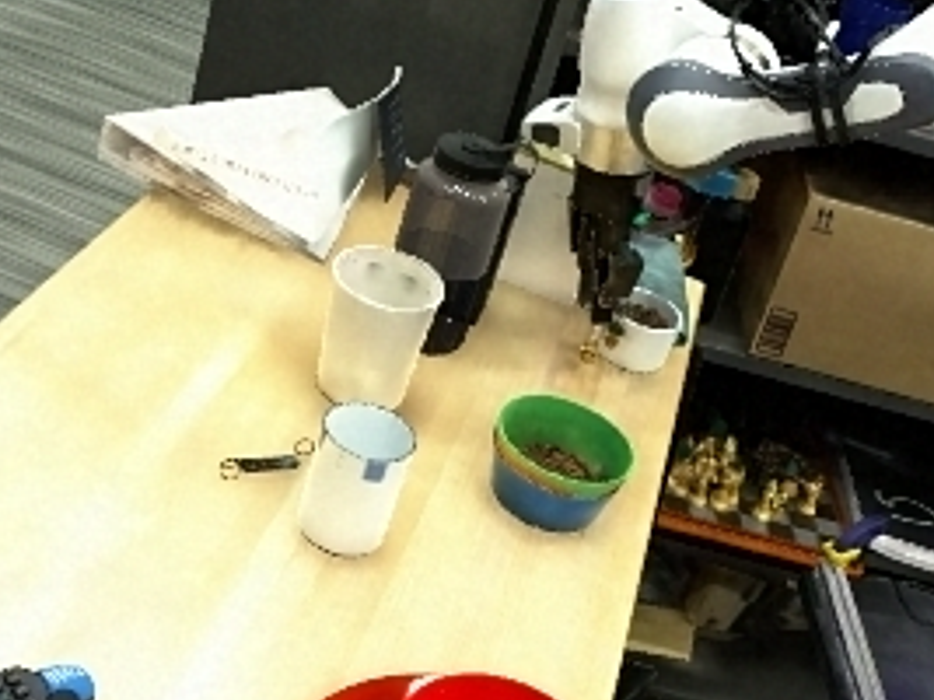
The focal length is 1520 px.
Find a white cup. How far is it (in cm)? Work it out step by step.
Location: (393, 288)
Edges: (325, 321), (426, 336)
Size in pixels = sqrt((426 - 325)^2 + (336 - 321)^2) = 102 px
Actual size: about 8.8 cm
Distance = focal length * actual size / size in pixels = 1520 * 8.8 / 102 = 131.1 cm
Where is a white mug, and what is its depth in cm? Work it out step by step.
Location: (369, 435)
Edges: (325, 552), (379, 406)
Size in pixels = sqrt((379 - 325)^2 + (552 - 406)^2) = 156 px
Actual size: about 11.8 cm
Distance = focal length * actual size / size in pixels = 1520 * 11.8 / 156 = 115.0 cm
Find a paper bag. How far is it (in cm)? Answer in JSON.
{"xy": [260, 173], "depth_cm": 154.6}
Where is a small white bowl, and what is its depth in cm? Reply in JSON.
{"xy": [617, 341], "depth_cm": 152.8}
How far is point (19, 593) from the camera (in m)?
1.049
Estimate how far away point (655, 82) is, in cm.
125.4
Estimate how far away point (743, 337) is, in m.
2.217
